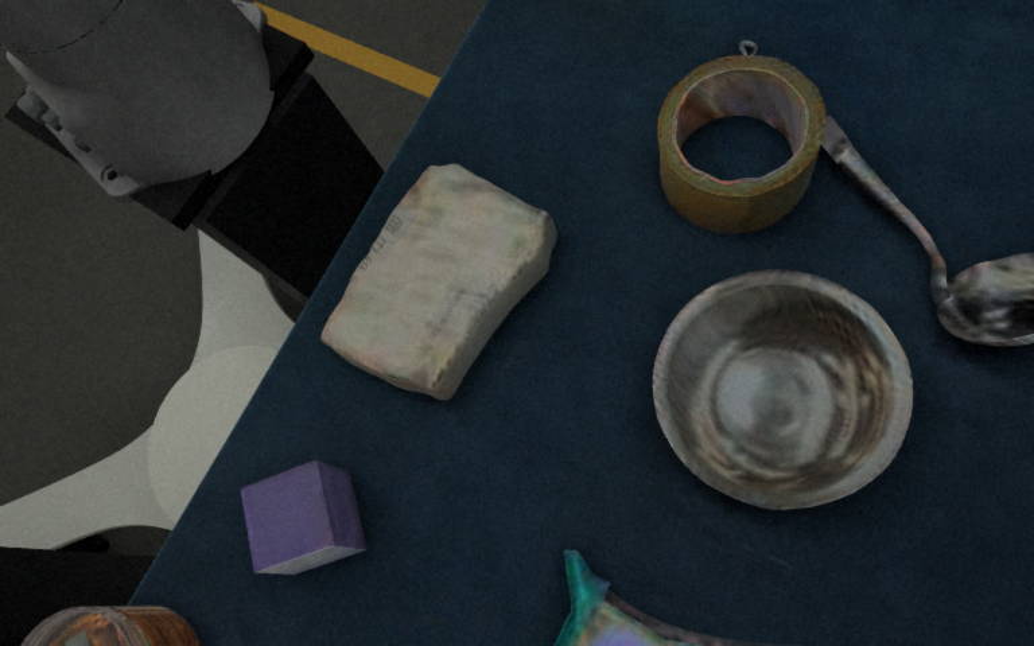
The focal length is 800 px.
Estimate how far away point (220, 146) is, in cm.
58.9
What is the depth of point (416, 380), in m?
0.489
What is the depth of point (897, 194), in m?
0.501
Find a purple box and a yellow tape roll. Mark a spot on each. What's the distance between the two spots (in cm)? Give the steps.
Purple box: pixel (300, 498), depth ≈ 46.6 cm
Yellow tape roll: pixel (774, 194), depth ≈ 46.9 cm
Offset across the image ≈ 32.7 cm
Depth offset = 46.9 − 46.6 = 0.3 cm
Total distance = √(offset across the image² + depth offset²) = √(32.7² + 0.3²) = 32.7 cm
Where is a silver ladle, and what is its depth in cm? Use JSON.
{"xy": [979, 310], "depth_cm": 46.6}
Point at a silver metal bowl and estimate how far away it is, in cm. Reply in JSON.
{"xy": [755, 388], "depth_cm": 48.1}
